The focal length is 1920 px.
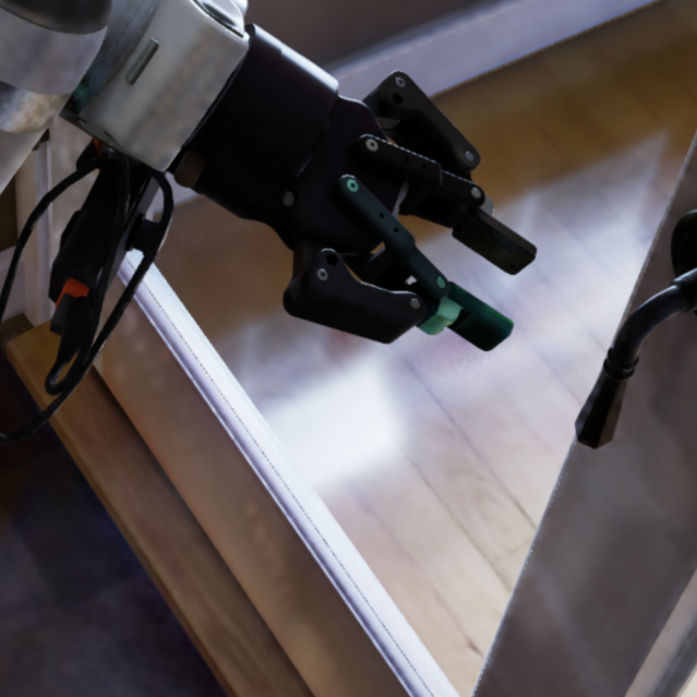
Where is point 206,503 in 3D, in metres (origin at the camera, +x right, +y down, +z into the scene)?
(-0.131, 0.143, 1.771)

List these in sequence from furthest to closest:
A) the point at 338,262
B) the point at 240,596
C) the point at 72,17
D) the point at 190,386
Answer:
the point at 240,596 > the point at 190,386 > the point at 338,262 > the point at 72,17

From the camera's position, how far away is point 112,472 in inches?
73.27

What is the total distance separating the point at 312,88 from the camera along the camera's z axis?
83.2 centimetres

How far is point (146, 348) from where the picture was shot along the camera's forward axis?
173.4 cm

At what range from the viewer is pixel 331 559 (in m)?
1.572

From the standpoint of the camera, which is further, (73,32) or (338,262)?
(338,262)

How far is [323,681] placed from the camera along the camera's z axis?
169.1 cm

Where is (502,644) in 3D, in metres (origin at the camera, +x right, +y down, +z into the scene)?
(0.106, 0.203, 1.322)

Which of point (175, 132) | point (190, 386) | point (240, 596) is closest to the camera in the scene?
point (175, 132)

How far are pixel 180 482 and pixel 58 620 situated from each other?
0.171 meters

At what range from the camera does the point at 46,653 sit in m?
1.778

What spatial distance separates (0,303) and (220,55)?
0.181 m

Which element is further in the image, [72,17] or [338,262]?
[338,262]

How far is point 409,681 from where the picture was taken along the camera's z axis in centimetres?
152.1

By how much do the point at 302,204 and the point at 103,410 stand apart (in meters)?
1.088

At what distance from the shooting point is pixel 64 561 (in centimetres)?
183.3

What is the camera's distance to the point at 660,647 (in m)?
1.146

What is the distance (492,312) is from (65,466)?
1.085 m

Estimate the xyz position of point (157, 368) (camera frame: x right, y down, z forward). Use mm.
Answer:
(-172, 18, 1730)

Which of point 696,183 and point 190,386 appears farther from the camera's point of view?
point 190,386

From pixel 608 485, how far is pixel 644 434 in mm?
67

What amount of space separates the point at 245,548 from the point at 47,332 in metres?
0.360
